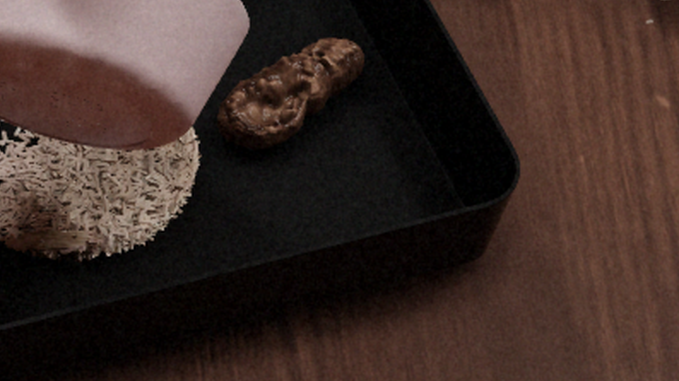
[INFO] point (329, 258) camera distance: 101 cm
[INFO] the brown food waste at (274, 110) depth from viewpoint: 109 cm
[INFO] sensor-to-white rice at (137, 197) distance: 105 cm
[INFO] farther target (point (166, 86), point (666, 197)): point (666, 197)
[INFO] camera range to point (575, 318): 105 cm
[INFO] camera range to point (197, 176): 108 cm
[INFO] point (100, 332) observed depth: 99 cm
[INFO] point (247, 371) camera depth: 102 cm
